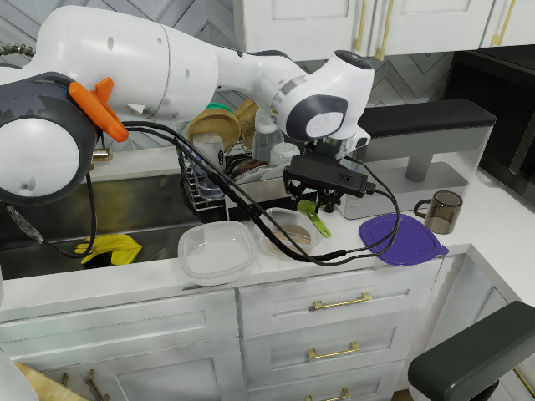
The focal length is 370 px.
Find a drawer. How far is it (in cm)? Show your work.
Pixel: (394, 335)
Opposite edges: (244, 359), (414, 336)
Apparent size = sqrt((414 - 244)^2 + (359 - 336)^2) = 172 px
Physical size: about 52.5 cm
Depth = focal length * physical size / apparent size = 370 * 52.5 / 172 = 112.9 cm
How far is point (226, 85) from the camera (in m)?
0.587
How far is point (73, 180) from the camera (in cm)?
33.1
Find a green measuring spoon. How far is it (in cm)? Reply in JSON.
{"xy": [309, 210], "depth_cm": 83.5}
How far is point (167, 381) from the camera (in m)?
1.055
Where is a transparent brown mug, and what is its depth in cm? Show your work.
Pixel: (444, 213)
Opposite edges: (425, 226), (457, 194)
Apparent size = sqrt((457 - 425)^2 + (226 - 194)^2) = 45 px
Physical size: about 10.8 cm
Depth = focal length * physical size / apparent size = 370 * 10.8 / 45 = 88.8 cm
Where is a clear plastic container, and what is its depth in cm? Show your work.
Pixel: (203, 248)
Opposite edges: (179, 262), (255, 243)
Apparent size = sqrt((255 - 179)^2 + (262 - 243)^2) = 78 px
Physical size: about 17.0 cm
Depth = focal length * physical size / apparent size = 370 * 17.0 / 78 = 80.6 cm
